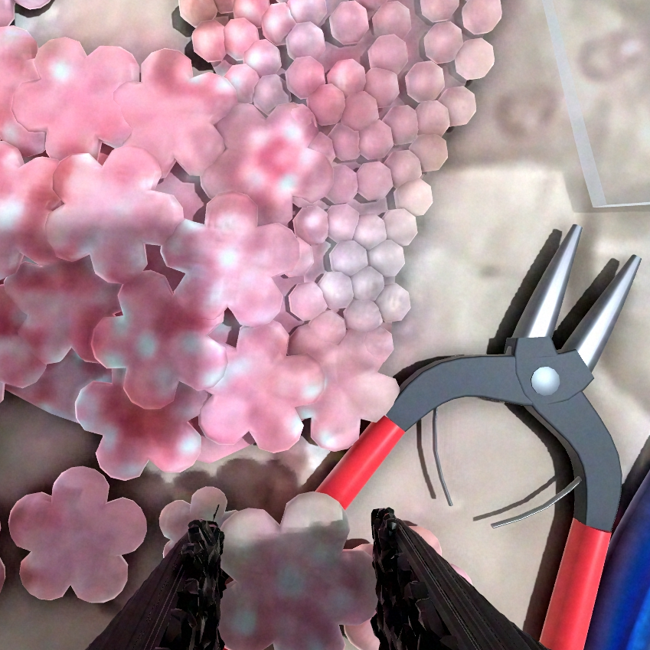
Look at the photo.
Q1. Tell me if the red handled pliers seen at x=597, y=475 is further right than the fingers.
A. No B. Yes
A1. B

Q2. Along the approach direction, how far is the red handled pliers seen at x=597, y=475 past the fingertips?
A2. 0.025 m.

